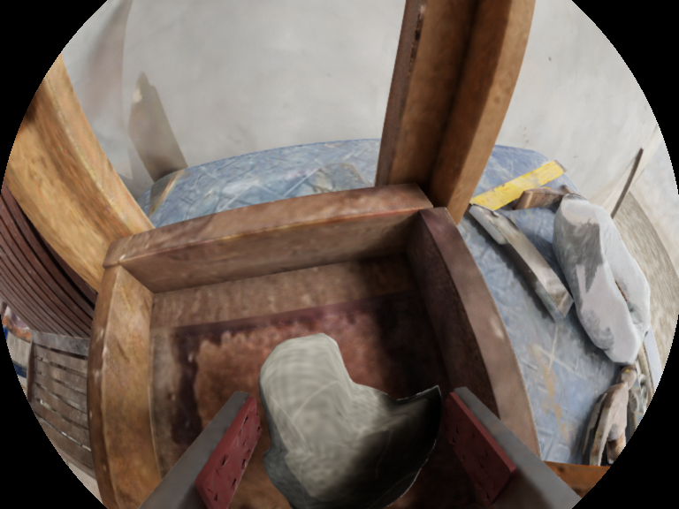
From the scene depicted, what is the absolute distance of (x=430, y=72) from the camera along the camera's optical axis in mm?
97

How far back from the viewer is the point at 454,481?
8.5 cm

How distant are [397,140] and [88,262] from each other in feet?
0.737

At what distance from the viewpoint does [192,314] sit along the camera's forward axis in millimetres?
145

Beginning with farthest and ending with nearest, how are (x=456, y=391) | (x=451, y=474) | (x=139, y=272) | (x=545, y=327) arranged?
1. (x=545, y=327)
2. (x=139, y=272)
3. (x=451, y=474)
4. (x=456, y=391)

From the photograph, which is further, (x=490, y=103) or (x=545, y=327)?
(x=545, y=327)

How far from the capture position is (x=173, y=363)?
0.124 m

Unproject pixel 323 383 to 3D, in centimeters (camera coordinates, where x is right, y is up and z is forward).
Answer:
(-0.5, -4.3, 7.2)

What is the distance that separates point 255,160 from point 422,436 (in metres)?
0.313

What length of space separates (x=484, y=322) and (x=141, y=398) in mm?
215

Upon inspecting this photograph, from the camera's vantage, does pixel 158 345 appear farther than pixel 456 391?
Yes

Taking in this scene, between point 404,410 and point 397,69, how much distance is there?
6.61 inches

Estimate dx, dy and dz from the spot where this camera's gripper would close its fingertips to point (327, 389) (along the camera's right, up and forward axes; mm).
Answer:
(-8, 10, 5)

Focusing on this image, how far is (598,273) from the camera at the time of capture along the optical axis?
0.124 m

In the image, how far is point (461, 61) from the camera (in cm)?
9.2

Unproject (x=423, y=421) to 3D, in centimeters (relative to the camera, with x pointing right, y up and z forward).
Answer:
(2.9, -5.7, 6.4)

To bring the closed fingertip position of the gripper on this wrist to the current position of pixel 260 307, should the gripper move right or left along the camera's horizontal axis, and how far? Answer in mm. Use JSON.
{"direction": "left", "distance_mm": 57}

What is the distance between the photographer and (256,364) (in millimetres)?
129

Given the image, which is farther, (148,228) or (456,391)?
(148,228)

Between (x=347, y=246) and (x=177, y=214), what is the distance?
0.680 feet

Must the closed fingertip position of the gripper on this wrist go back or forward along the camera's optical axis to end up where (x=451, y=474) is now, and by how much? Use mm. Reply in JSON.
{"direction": "forward", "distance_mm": 22}

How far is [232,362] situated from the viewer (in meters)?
0.128

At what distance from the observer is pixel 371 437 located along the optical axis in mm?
62

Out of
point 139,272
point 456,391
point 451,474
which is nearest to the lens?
point 456,391

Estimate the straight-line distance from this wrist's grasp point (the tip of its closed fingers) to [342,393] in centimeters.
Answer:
1.0

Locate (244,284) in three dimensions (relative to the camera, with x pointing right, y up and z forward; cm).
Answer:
(-6.8, -2.2, 15.9)

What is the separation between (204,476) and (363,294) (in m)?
0.137
